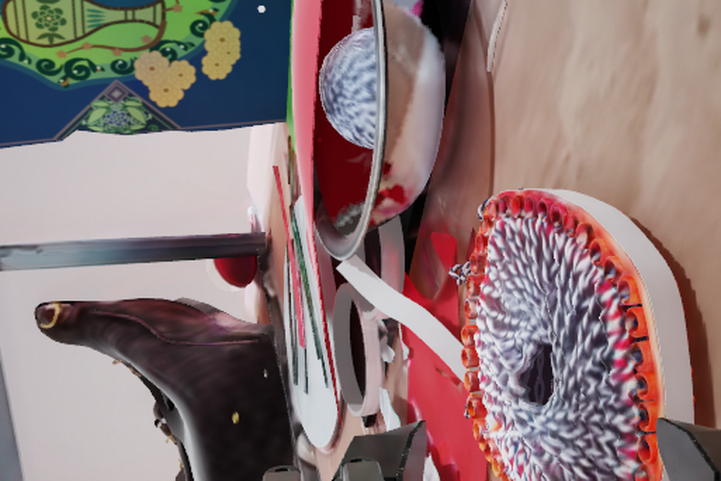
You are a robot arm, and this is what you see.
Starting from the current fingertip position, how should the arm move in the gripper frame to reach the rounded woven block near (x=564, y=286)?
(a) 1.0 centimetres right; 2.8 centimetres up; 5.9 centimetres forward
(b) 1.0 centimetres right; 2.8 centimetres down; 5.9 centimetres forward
a
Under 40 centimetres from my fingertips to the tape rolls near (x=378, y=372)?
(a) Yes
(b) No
a
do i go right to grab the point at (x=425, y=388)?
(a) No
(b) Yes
a
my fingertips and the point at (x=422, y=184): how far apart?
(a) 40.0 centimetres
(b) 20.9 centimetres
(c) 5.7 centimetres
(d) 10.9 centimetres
b
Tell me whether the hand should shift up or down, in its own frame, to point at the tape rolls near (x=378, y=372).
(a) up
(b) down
b
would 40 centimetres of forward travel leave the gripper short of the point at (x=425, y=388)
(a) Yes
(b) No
b
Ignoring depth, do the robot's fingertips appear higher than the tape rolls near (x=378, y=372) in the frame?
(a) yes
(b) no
b
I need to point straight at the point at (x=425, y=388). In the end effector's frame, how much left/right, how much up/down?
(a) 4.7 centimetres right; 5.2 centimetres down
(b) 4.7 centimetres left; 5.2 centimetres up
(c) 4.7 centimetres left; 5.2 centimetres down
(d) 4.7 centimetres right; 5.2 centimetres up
c
